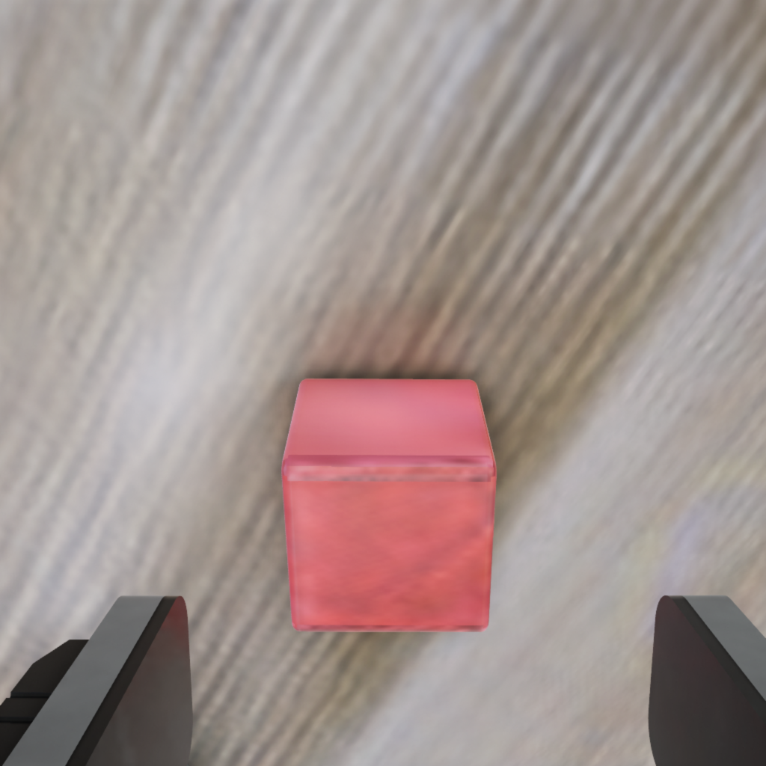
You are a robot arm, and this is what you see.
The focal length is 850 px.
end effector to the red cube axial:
0.020m
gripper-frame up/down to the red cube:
Up by 0.015m
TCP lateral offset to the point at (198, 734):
Left by 0.042m
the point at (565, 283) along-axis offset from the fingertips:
0.046m
